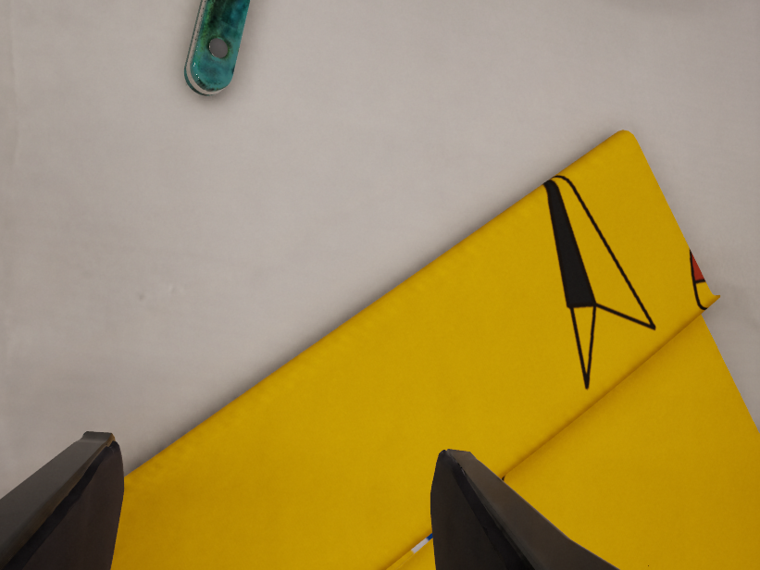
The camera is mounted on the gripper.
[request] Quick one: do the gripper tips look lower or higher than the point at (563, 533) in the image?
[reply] higher
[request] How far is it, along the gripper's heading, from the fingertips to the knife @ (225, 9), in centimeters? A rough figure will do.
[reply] roughly 18 centimeters
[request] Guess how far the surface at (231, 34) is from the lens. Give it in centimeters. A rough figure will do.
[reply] roughly 29 centimeters
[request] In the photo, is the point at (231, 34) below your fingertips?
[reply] no
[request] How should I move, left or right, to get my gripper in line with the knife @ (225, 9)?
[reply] left
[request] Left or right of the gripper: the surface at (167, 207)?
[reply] left
